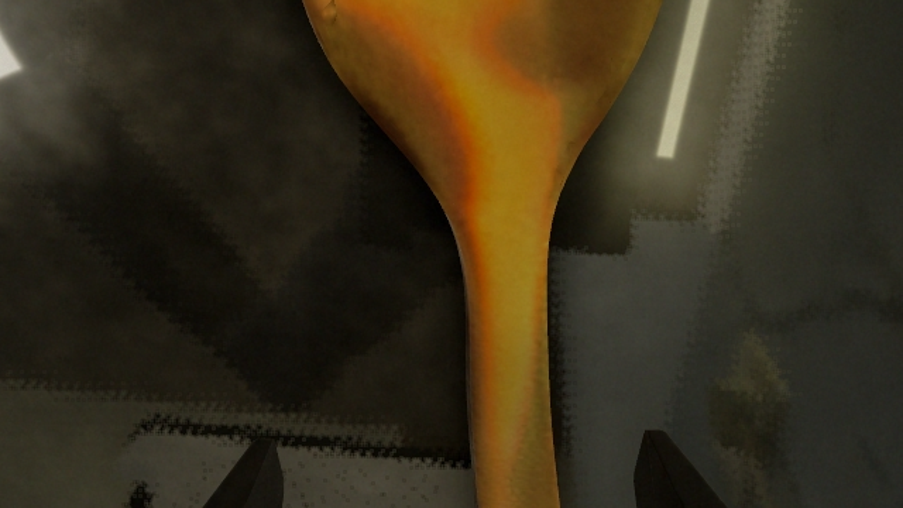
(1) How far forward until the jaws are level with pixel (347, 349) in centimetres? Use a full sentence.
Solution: The forward distance from the fingertips along the approach axis to pixel (347, 349) is 5.5 centimetres.
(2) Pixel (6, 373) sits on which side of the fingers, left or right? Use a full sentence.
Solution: The side of the gripper that pixel (6, 373) is on is the left.
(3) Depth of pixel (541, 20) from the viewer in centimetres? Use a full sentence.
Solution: From the lens, pixel (541, 20) is about 14.2 centimetres away.
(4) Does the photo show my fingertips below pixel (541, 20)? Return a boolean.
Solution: True.
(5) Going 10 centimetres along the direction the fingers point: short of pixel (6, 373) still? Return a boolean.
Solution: false
